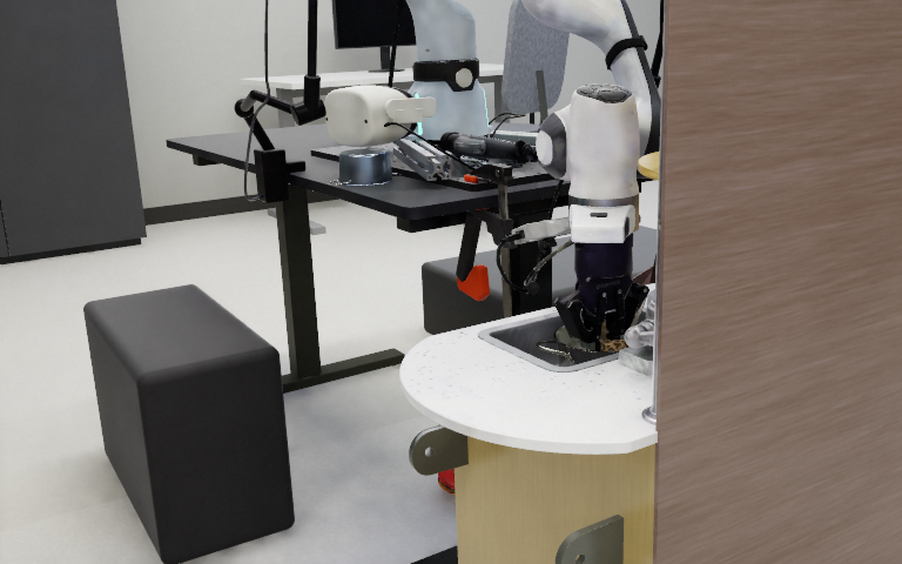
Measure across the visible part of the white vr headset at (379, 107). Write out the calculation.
True size ≈ 9.5 cm
Edge pixels: (379, 86), (379, 144)
Apparent size = 144 - 86 = 58 px
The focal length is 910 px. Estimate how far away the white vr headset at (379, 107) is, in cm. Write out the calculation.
Depth = focal length · true size / apparent size = 910 · 9.5 / 58 = 149.1 cm
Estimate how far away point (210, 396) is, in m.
1.66
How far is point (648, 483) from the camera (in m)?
0.92
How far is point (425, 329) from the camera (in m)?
2.94
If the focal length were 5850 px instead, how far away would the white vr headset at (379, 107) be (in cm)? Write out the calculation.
Depth = focal length · true size / apparent size = 5850 · 9.5 / 58 = 958.2 cm
